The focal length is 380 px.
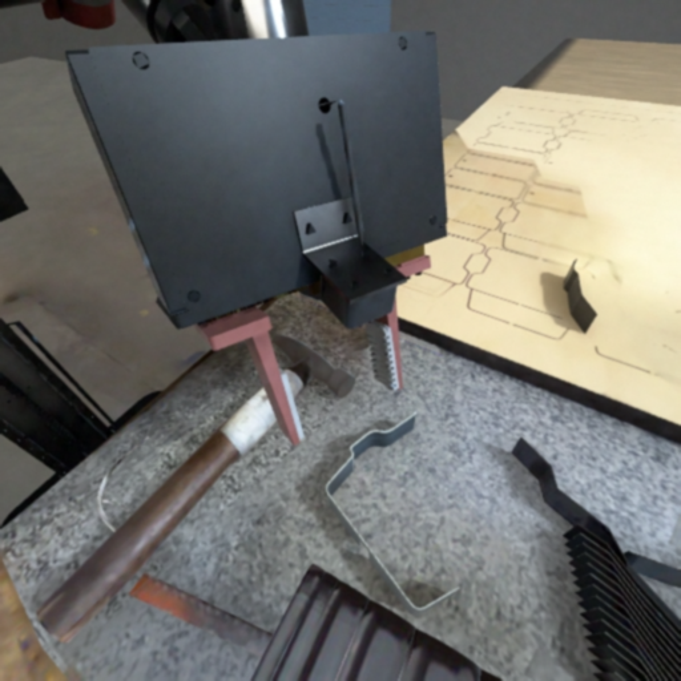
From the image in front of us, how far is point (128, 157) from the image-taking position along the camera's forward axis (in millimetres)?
120

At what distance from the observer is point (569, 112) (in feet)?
2.294

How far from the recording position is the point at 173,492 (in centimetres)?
25.1

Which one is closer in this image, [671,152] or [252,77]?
[252,77]

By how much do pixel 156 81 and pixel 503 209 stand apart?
459 mm

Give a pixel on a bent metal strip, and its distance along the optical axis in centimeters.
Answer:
[403, 428], 29.1 centimeters

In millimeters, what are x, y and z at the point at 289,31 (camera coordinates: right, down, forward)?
(-18, -111, 137)

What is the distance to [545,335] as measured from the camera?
33.9 centimetres

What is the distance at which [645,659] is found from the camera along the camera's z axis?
0.188 metres

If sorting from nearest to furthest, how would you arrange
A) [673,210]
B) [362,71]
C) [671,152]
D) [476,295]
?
[362,71]
[476,295]
[673,210]
[671,152]

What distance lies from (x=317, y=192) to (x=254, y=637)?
0.793 feet

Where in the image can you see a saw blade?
[142, 591]

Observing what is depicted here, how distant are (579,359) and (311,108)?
0.960 feet

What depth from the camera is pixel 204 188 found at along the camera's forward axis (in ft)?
0.439

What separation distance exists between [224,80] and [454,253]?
34.2 centimetres

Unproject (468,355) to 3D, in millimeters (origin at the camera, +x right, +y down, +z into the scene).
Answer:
(116, 14, 346)

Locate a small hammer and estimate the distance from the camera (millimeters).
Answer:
(75, 605), 212 millimeters

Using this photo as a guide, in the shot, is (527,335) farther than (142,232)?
Yes

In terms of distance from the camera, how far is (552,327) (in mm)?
345

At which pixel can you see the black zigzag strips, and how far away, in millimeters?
[589, 542], 224 millimeters

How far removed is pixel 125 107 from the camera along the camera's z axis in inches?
4.58
